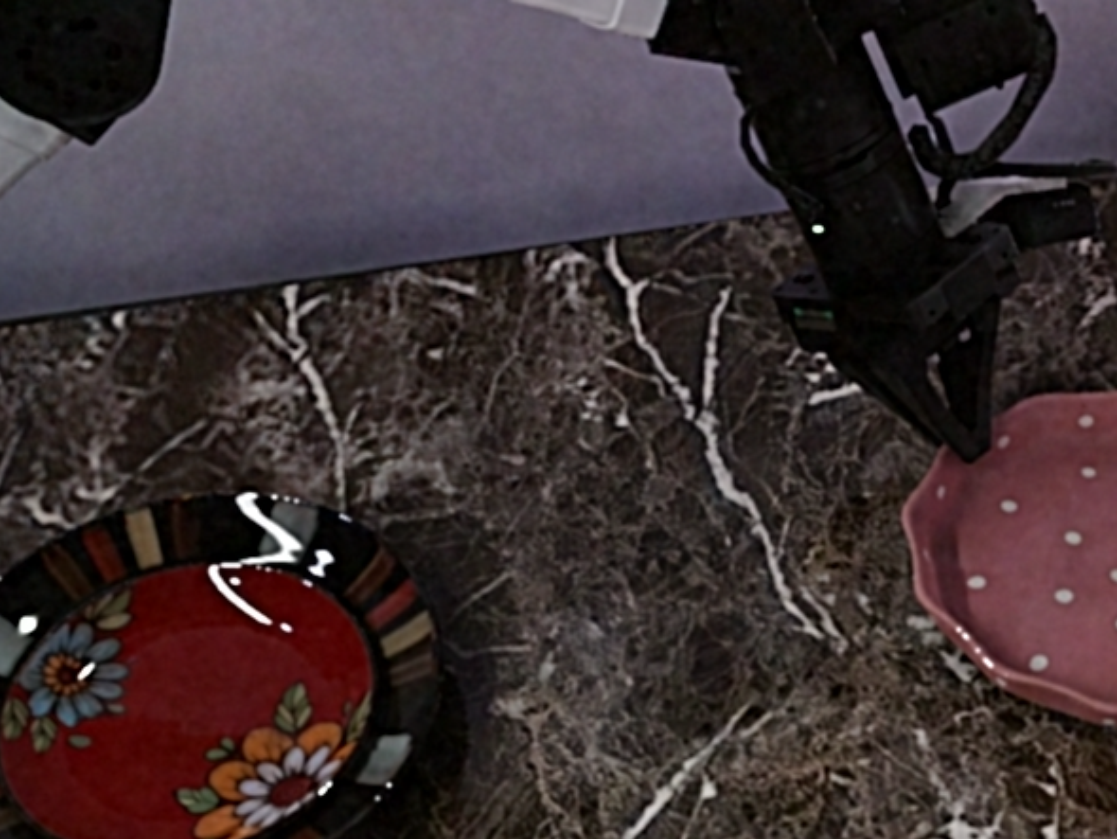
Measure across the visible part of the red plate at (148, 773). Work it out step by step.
True span ≈ 16.0 cm
Edge pixels: (3, 787), (369, 641)
Span in pixels = √((369 − 3)² + (787 − 641)²) = 394 px
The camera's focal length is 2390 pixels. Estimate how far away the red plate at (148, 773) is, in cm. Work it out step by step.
Distance = focal length × true span / span in pixels = 2390 × 16.0 / 394 = 97.1 cm
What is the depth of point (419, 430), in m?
1.14
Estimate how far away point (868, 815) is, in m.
1.00
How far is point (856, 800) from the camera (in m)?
1.01
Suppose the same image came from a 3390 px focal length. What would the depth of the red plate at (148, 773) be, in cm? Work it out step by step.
Distance = focal length × true span / span in pixels = 3390 × 16.0 / 394 = 137.7 cm
